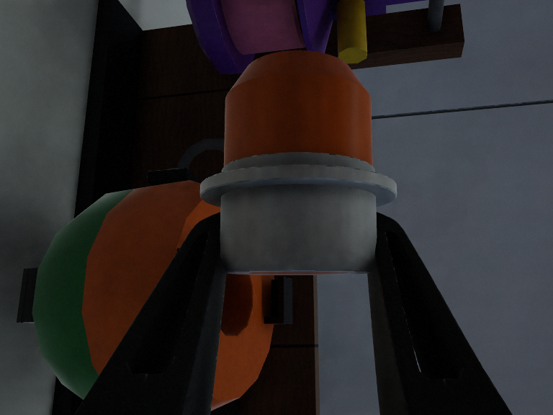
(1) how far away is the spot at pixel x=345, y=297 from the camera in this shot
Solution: 51.1 centimeters
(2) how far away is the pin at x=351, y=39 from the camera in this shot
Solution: 28.8 centimeters
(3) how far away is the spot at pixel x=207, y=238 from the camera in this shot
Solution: 12.3 centimeters
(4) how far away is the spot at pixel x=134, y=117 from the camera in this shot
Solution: 39.2 centimeters
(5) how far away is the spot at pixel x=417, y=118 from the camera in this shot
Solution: 55.4 centimeters
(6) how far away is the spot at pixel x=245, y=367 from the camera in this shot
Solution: 24.2 centimeters
